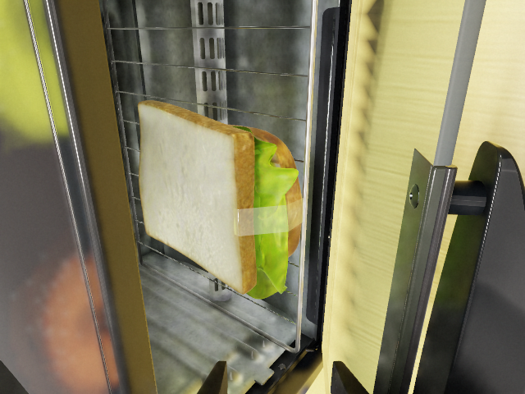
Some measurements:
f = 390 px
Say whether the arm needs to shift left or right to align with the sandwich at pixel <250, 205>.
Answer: left
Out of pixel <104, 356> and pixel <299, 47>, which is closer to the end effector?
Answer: pixel <104, 356>
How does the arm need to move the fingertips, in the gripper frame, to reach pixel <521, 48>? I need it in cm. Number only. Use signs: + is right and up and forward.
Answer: [13.3, 10.2, 12.2]
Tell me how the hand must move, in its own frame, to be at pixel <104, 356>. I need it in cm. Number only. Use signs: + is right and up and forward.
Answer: [-7.1, -1.5, 2.3]
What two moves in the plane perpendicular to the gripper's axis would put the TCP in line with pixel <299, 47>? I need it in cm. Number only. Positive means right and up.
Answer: [1.8, 10.1]
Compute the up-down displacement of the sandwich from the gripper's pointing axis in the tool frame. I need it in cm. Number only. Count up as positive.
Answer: 1.3
